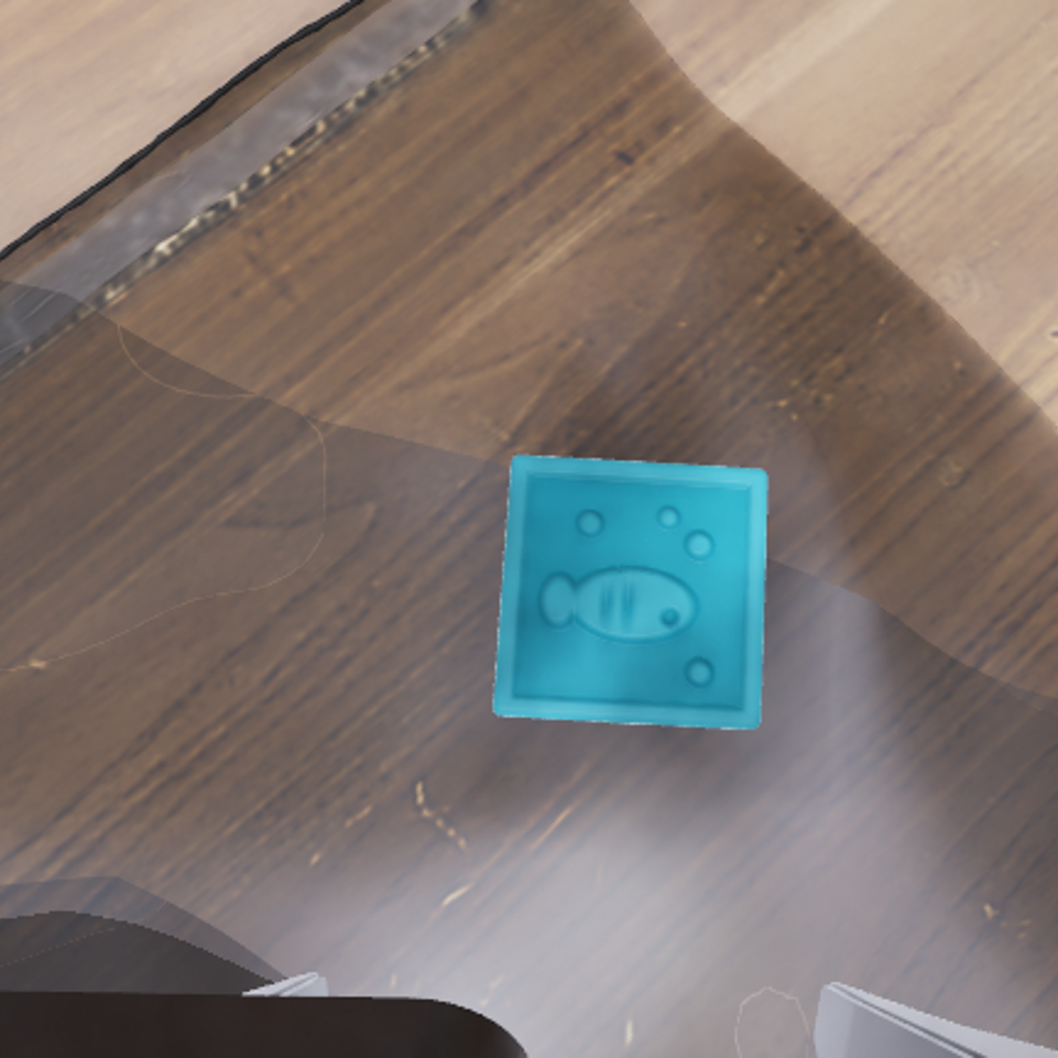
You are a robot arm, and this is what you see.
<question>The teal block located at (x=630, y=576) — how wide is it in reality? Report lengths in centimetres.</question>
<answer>It measures about 5.3 cm.</answer>
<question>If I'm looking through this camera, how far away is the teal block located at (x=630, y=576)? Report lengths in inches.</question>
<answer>About 8.0 in from the camera.</answer>
